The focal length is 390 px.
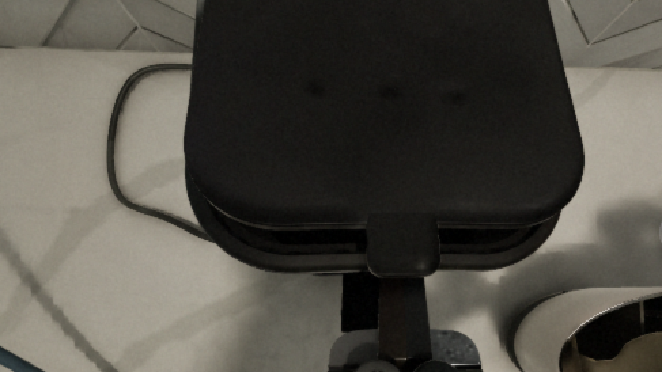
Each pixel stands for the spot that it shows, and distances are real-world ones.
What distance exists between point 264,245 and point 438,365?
0.079 meters

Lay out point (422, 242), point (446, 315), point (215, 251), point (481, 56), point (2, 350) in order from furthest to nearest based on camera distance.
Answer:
point (215, 251)
point (446, 315)
point (2, 350)
point (481, 56)
point (422, 242)

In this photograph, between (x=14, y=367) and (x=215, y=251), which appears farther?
(x=215, y=251)

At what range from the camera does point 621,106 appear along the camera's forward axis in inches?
16.09

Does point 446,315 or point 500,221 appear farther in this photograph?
point 446,315

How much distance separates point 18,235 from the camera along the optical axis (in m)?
0.401

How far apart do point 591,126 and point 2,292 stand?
1.993 feet

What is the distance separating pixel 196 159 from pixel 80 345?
34.4cm

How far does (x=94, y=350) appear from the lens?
0.372 metres

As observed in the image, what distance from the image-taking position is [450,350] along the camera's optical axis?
0.087 m

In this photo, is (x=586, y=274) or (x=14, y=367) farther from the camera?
(x=586, y=274)

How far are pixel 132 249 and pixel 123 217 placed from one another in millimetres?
32

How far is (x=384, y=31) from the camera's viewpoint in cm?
13.7

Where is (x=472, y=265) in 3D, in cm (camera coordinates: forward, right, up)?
(13.2, 5.2, -2.9)

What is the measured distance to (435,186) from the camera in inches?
4.44

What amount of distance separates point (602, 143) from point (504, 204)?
392 mm

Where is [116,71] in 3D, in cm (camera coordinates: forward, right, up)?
(44.0, -20.7, 11.3)

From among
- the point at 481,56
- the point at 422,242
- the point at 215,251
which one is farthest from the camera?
the point at 215,251

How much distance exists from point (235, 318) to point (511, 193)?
0.321m

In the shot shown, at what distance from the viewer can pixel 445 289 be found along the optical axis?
36.8cm

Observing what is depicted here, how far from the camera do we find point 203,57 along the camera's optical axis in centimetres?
13.5

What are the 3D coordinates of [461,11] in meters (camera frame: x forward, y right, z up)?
(0.141, 0.050, 0.064)

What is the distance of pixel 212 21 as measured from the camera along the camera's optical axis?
5.56 inches
